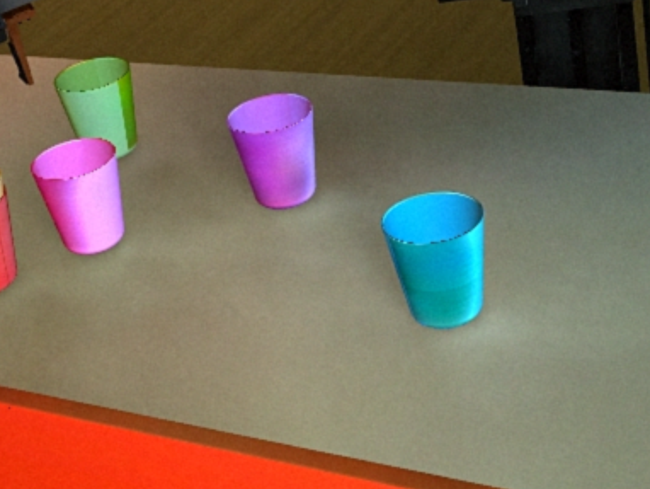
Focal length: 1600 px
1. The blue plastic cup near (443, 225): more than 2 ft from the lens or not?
yep
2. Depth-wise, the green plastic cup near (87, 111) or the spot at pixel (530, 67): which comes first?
the green plastic cup near (87, 111)
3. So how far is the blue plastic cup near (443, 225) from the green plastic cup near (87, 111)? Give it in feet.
about 1.4 ft
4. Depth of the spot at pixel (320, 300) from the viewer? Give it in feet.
about 4.2 ft
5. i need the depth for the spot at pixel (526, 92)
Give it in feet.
about 5.0 ft
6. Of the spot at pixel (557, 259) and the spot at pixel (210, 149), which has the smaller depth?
the spot at pixel (557, 259)
